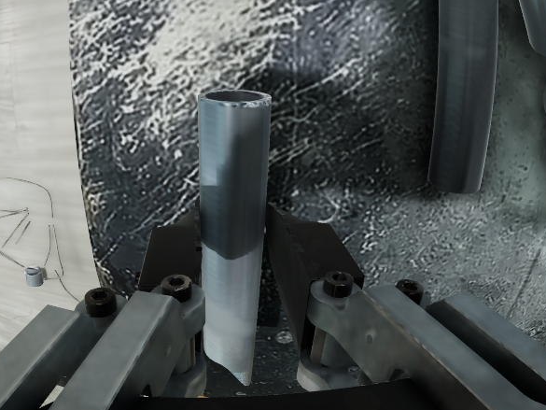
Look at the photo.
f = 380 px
What's the depth of the long grey pipe at <225, 162> in this frame in cm?
Around 10.4 cm
closer to camera: the point at <54, 236> or the point at <203, 250>?
The point at <203, 250>
What is the Euclidean distance between the point at <441, 47> and the long grey pipe at <225, 162> in cm?
Around 8.5 cm
